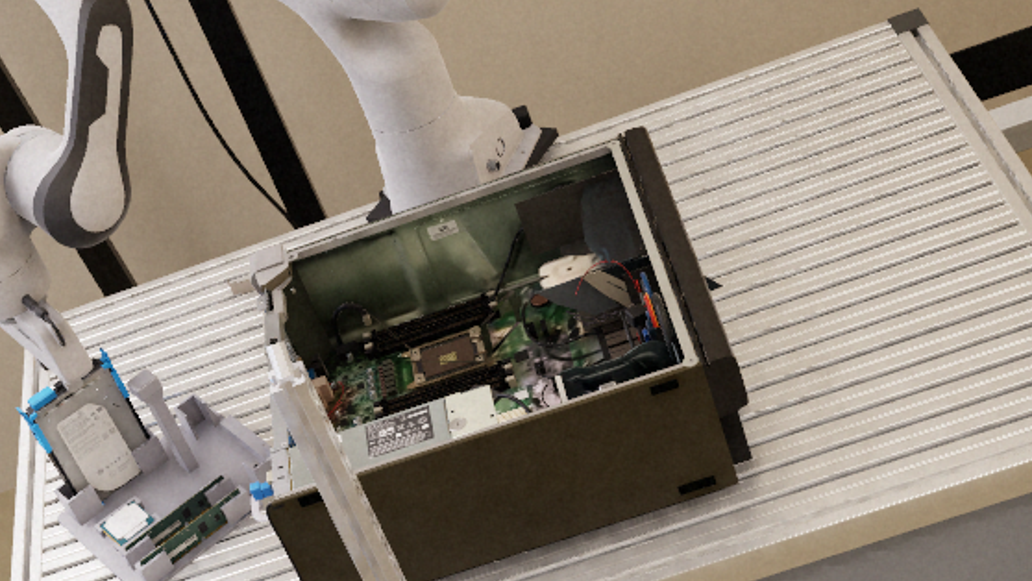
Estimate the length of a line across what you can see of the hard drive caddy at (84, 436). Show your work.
Physical size ≈ 11.1 cm
Edge pixels: (50, 458), (133, 405)
Apparent size = √((133 - 50)² + (458 - 405)²) = 98 px
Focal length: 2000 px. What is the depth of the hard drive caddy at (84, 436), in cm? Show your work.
Depth = focal length × physical size / apparent size = 2000 × 11.1 / 98 = 226.5 cm
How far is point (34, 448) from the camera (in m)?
2.45
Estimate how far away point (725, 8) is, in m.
3.32
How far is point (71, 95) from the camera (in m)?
2.00
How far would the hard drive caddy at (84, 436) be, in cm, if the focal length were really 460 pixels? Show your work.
Depth = focal length × physical size / apparent size = 460 × 11.1 / 98 = 52.1 cm
